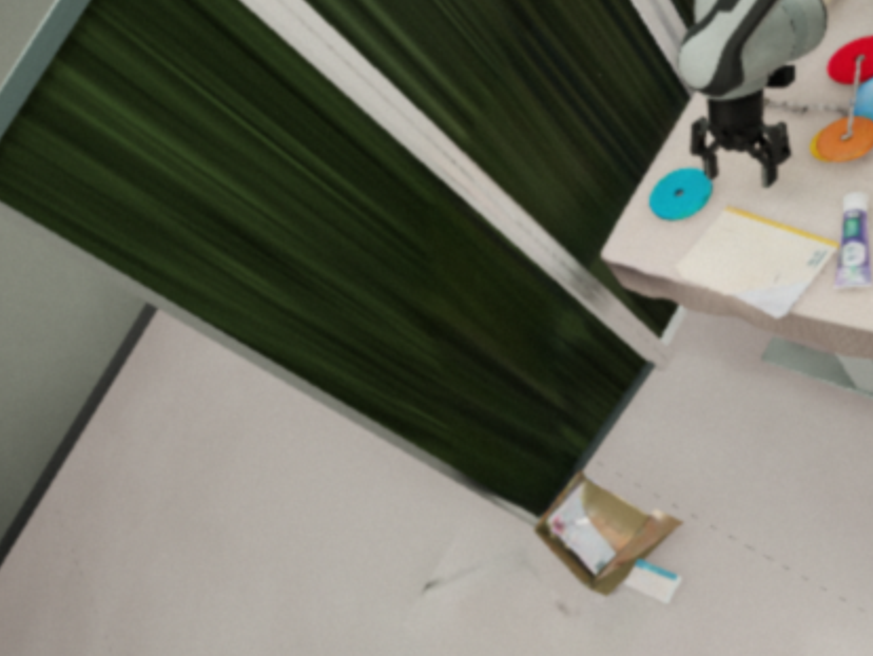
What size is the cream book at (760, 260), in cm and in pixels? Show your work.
Real size ≈ 20.9 cm
Edges: (702, 235), (811, 282)
Size in the image = √((811 - 702)² + (282 - 235)²) = 119 px
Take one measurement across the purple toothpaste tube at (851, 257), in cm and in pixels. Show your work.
Real size ≈ 12.6 cm
Edges: (848, 211), (853, 286)
Size in the image = √((853 - 848)² + (286 - 211)²) = 75 px
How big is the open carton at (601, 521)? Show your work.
Real size ≈ 26.8 cm
Edges: (567, 487), (638, 558)
Size in the image = √((638 - 567)² + (558 - 487)²) = 100 px
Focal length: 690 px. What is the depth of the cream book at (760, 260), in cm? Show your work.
Depth = focal length · real size / size in the image = 690 · 20.9 / 119 = 121.2 cm
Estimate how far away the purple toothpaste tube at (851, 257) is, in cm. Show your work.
Depth = focal length · real size / size in the image = 690 · 12.6 / 75 = 115.9 cm
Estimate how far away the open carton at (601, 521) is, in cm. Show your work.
Depth = focal length · real size / size in the image = 690 · 26.8 / 100 = 184.9 cm
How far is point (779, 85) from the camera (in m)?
1.042
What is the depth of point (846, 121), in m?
1.191
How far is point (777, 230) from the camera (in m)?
1.209
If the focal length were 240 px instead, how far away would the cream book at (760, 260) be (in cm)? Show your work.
Depth = focal length · real size / size in the image = 240 · 20.9 / 119 = 42.2 cm
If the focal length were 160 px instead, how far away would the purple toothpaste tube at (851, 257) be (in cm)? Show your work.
Depth = focal length · real size / size in the image = 160 · 12.6 / 75 = 26.9 cm
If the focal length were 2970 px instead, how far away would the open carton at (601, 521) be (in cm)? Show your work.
Depth = focal length · real size / size in the image = 2970 · 26.8 / 100 = 796.0 cm
